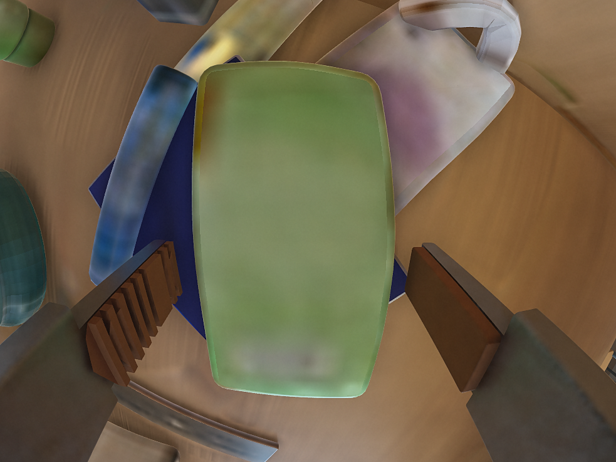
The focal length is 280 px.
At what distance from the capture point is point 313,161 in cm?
6.2

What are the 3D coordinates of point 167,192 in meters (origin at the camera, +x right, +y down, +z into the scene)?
(-0.041, -0.011, 0.075)

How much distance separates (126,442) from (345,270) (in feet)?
0.61

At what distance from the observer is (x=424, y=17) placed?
0.07 meters

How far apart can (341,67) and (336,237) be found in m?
0.05

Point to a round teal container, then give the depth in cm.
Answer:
(2, 182), 7.7 cm

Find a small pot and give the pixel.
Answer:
[47, 46]

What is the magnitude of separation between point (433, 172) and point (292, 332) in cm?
6.7

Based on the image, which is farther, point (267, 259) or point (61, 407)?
point (267, 259)

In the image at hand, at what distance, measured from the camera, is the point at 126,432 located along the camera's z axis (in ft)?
0.41

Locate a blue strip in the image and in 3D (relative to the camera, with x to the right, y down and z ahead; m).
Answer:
(140, 141), at (-0.043, -0.023, 0.061)

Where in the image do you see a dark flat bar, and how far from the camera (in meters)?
(197,434), 0.124 meters

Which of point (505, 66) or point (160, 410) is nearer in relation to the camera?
point (505, 66)

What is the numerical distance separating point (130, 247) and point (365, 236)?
0.223 ft

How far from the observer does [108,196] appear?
65mm

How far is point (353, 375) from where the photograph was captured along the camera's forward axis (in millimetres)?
75

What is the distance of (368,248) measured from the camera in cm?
6.7

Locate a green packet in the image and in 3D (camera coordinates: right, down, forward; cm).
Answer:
[298,175], at (-0.2, -1.2, 6.2)

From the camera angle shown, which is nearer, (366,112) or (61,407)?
(61,407)

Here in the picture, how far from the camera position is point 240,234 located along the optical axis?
2.54 inches

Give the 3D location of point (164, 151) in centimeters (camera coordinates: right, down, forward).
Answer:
(-4.0, -2.2, 6.9)

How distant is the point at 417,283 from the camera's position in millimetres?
68
